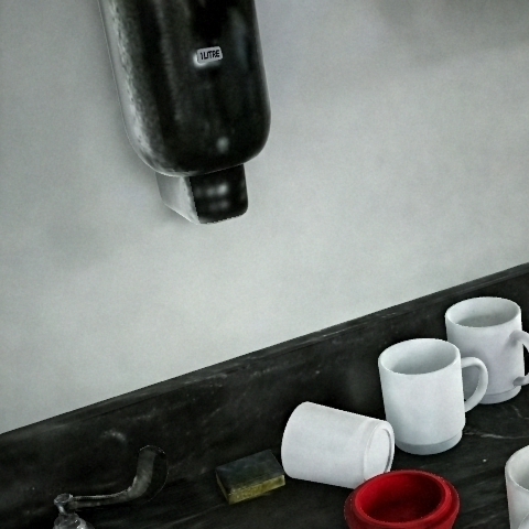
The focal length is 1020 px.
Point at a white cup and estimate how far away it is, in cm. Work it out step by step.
Position in the image: (349, 438)
Edge pixels: (283, 436), (393, 458)
Size in the image = √((393 − 283)² + (458 − 436)²) = 112 px
Actual size ≈ 10.6 cm
Depth = focal length × actual size / size in the image = 1020 × 10.6 / 112 = 96.5 cm
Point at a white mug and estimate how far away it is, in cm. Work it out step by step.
Position in the image: (424, 429)
Edge pixels: (428, 338), (444, 450)
Size in the image = √((444 − 428)² + (450 − 338)²) = 113 px
Actual size ≈ 11.1 cm
Depth = focal length × actual size / size in the image = 1020 × 11.1 / 113 = 100.2 cm
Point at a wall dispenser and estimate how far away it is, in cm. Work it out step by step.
Position in the image: (159, 45)
Edge pixels: (122, 117), (269, 94)
Size in the image = √((269 − 122)² + (117 − 94)²) = 149 px
Actual size ≈ 12.2 cm
Depth = focal length × actual size / size in the image = 1020 × 12.2 / 149 = 83.5 cm
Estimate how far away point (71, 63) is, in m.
0.86
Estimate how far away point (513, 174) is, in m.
1.11
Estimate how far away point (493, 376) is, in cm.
103.9
